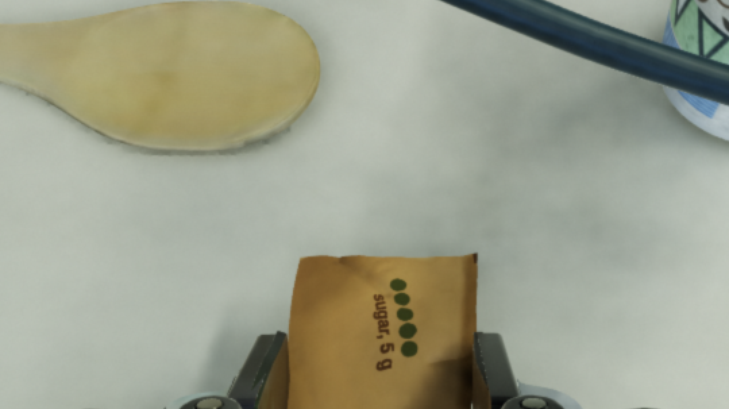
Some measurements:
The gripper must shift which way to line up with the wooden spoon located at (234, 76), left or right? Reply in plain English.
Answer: To center on the wooden spoon located at (234, 76), the arm must translate left.
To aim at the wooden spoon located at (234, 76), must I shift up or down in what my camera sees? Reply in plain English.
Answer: In the camera picture, the jaws need to travel toward the wooden spoon located at (234, 76) by going up.
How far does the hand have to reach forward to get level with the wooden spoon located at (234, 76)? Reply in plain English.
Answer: Ignoring sideways offset, the wooden spoon located at (234, 76) is ahead of the fingertips along the gripper's axis by 0.113 m.
